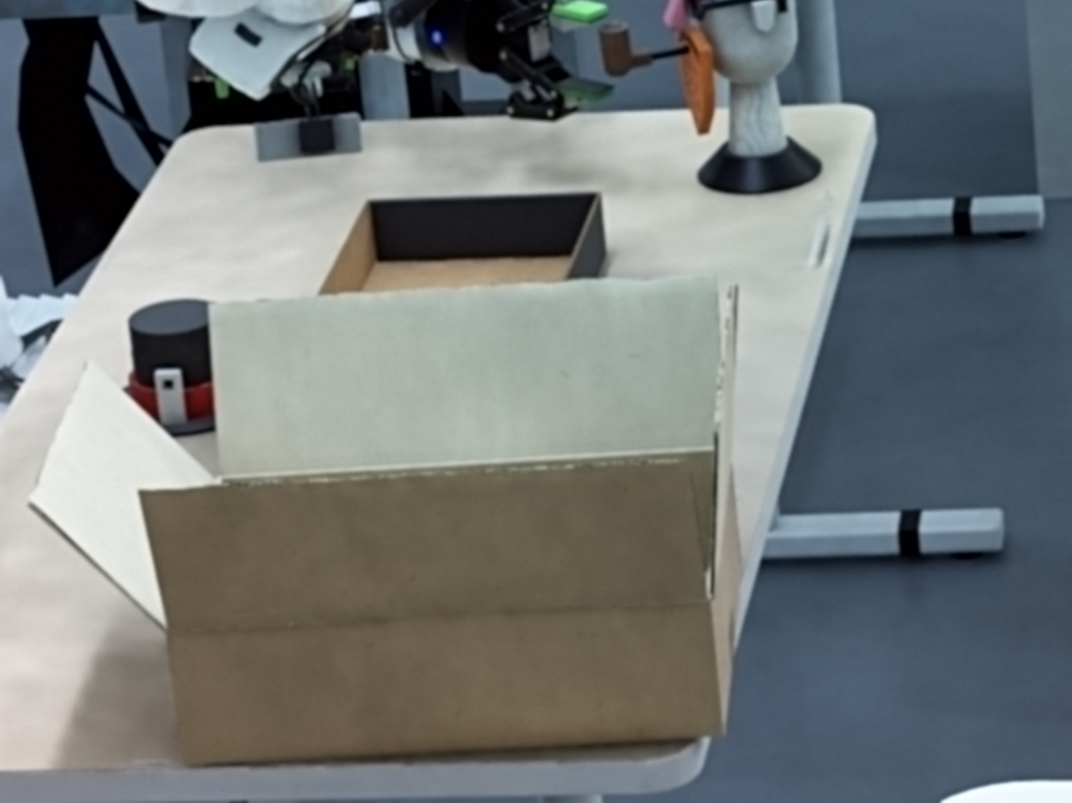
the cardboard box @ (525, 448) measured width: 0.43 metres
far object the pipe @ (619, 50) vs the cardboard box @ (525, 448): the pipe
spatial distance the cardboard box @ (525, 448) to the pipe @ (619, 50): 0.75 metres
